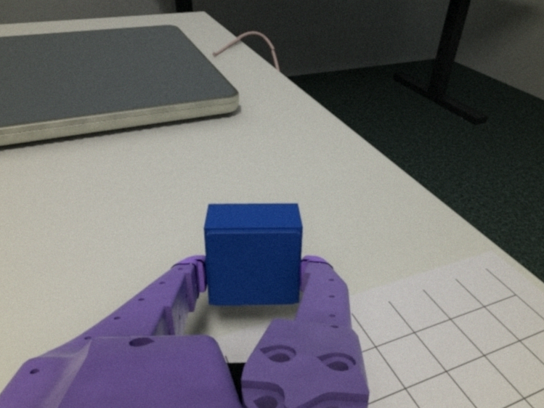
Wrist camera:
farther item, pixel x=26, y=231 vs the blue block at x=253, y=241:
Pixel x=26, y=231.
farther one between pixel x=318, y=282 and the laptop at x=100, y=78:
The laptop at x=100, y=78.
pixel x=22, y=209 depth:
0.217m.
pixel x=428, y=169 camera range:
1.701m.
pixel x=216, y=128 depth (from camera):
0.298m.
